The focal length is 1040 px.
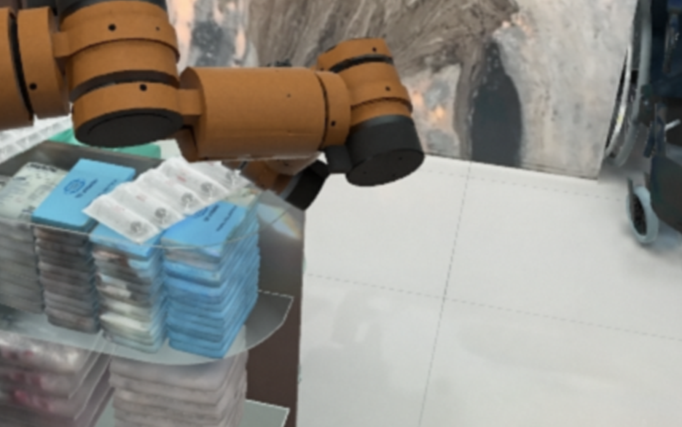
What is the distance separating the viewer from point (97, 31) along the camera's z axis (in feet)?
3.544

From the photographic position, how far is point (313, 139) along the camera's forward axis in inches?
46.83

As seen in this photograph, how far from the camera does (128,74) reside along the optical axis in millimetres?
1088

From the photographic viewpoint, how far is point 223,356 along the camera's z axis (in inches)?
68.60

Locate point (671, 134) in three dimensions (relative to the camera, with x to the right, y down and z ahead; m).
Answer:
(1.030, -0.248, 3.298)

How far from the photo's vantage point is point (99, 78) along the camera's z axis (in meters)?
1.084

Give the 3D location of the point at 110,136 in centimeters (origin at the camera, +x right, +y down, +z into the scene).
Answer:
(-25.2, -8.5, 112.7)

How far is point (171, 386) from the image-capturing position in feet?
5.933

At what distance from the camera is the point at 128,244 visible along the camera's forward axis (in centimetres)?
162.7

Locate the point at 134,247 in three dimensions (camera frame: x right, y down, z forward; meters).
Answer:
(-0.324, 0.053, 1.621)

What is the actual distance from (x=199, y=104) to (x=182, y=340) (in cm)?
70.3

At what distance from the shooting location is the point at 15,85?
3.512ft

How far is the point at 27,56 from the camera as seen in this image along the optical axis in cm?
107.2
